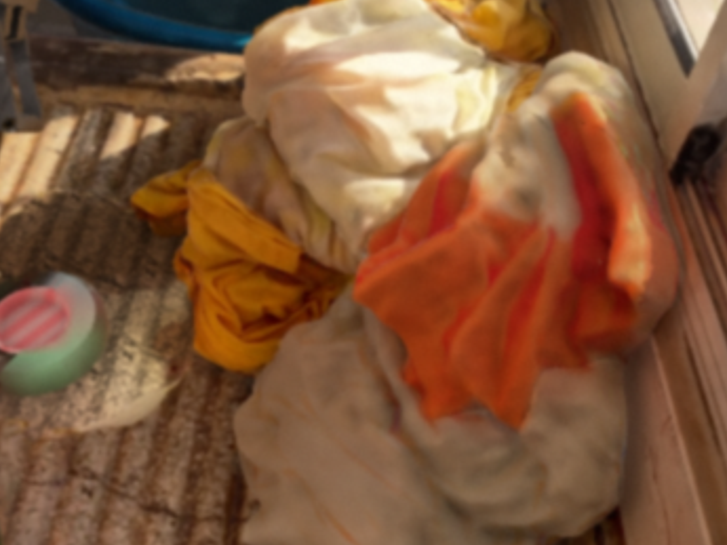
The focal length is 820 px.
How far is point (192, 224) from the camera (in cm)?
52.0
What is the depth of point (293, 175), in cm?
52.0
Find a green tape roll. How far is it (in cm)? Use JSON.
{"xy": [57, 320], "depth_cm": 55.8}
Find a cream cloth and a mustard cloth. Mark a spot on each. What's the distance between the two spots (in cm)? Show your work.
Cream cloth: pixel (342, 493), depth ≈ 45.6 cm
Mustard cloth: pixel (272, 278), depth ≈ 54.5 cm
Offset across the image ≈ 12.8 cm
Depth offset = 54.5 - 45.6 = 8.9 cm
Total distance = sqrt(offset across the image^2 + depth offset^2) = sqrt(12.8^2 + 8.9^2) = 15.6 cm
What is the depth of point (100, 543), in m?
0.489
